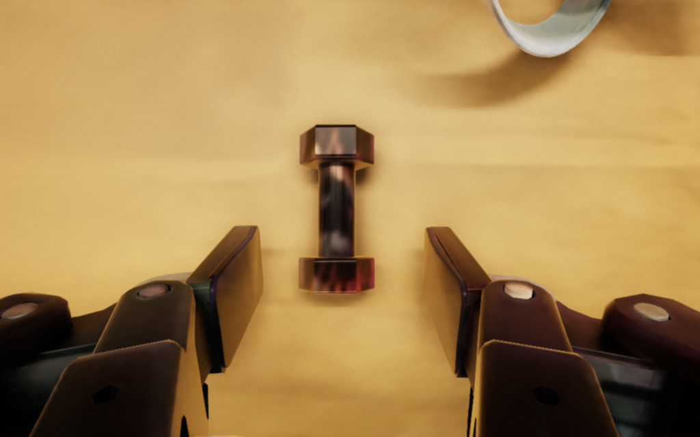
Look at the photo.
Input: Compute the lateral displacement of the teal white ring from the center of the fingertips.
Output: 73 mm to the right
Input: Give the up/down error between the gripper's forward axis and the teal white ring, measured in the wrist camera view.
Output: 70 mm up
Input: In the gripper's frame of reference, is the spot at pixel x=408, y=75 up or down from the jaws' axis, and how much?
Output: 52 mm up
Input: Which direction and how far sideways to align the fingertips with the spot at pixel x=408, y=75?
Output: 22 mm to the right
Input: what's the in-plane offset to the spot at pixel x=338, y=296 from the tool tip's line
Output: 2 mm to the left / 17 mm down
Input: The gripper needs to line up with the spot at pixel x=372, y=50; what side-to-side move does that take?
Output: 10 mm to the right
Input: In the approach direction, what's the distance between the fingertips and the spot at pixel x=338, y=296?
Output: 6 mm
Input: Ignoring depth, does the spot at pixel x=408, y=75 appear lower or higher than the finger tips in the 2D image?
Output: higher
